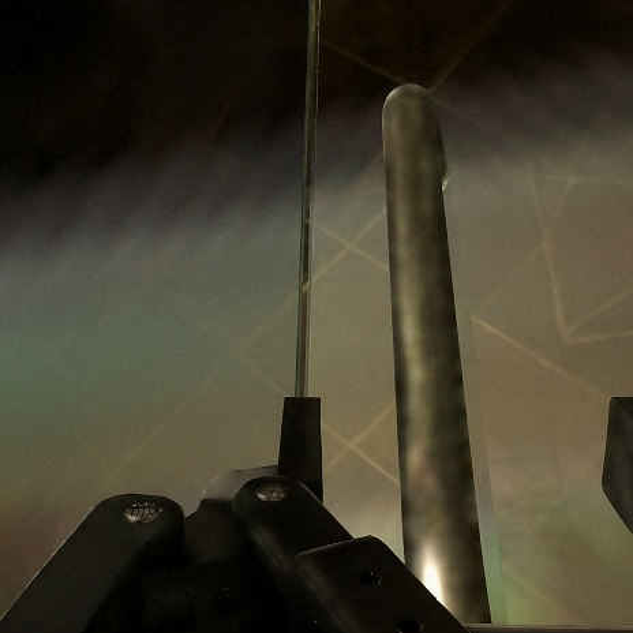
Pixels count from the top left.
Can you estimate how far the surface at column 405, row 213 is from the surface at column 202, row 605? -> About 0.157m apart.
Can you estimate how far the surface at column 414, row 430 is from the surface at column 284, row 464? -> About 0.076m apart.
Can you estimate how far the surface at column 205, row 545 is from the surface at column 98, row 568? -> About 0.019m apart.
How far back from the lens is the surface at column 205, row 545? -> 0.116m from the camera.
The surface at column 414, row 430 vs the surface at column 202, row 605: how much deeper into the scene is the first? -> Close to 0.089m.
